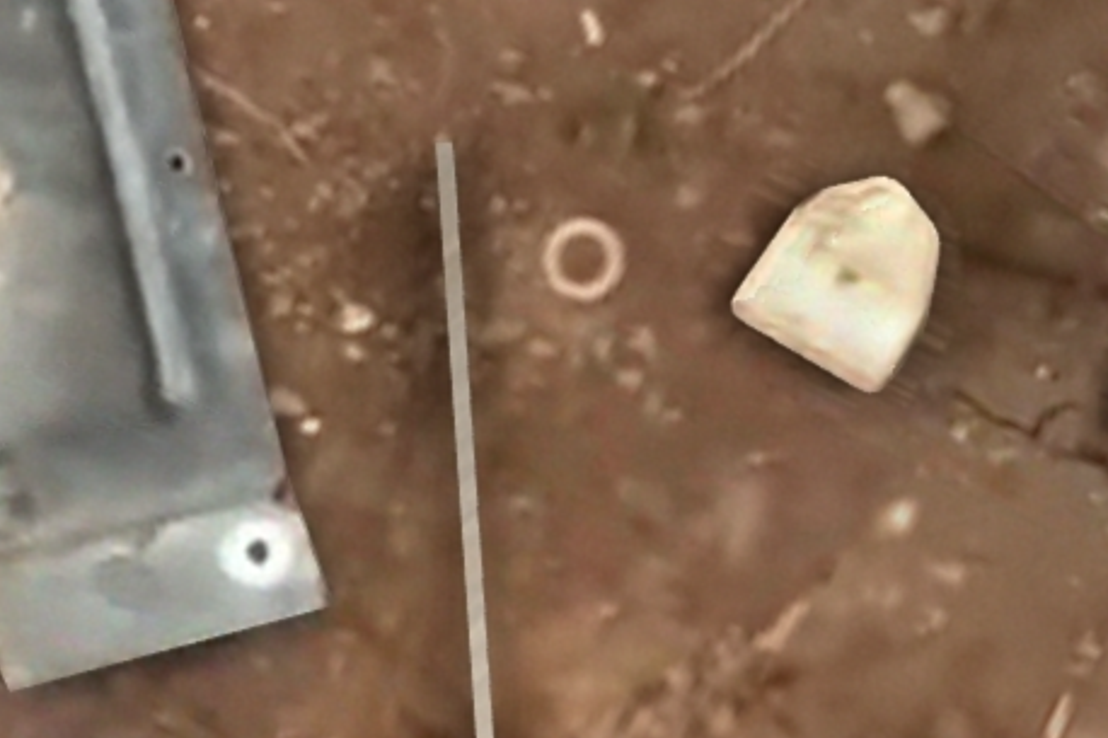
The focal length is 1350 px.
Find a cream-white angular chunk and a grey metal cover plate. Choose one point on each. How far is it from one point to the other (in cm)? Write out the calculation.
Cream-white angular chunk: pixel (814, 274), depth ~ 26.2 cm
Grey metal cover plate: pixel (105, 470), depth ~ 26.9 cm
Offset in the image plane ~ 14.4 cm
Depth offset = 26.9 - 26.2 = 0.7 cm
Total distance = sqrt(offset in the image plane**2 + depth offset**2) = sqrt(14.4**2 + 0.7**2) = 14.4 cm
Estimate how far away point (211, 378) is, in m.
0.269
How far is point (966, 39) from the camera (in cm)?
27.3
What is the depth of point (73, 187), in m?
0.255
